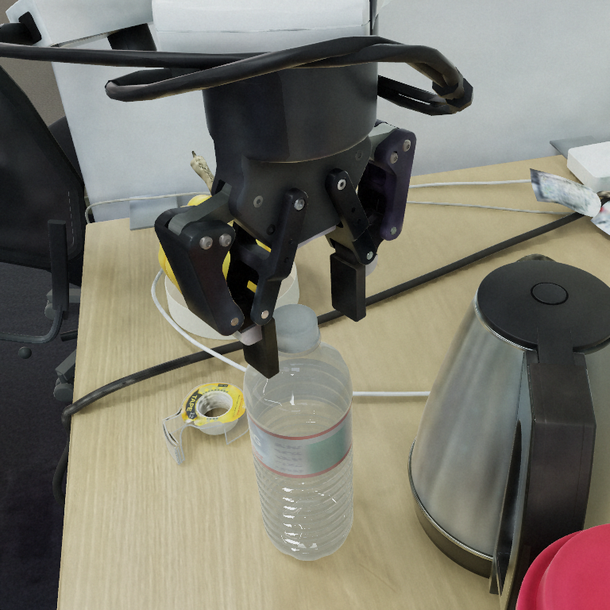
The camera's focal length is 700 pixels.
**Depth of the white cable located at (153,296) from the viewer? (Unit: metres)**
0.670 meters

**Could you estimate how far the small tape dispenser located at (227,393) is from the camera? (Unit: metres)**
0.580 meters

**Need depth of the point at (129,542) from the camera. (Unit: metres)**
0.499 meters

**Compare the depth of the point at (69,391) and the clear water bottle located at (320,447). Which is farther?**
the point at (69,391)

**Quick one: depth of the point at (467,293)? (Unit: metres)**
0.698 meters

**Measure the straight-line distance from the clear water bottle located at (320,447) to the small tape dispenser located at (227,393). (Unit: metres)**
0.192 meters

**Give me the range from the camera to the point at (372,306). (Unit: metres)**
0.690 meters

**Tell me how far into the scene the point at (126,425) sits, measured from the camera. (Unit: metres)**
0.585 meters

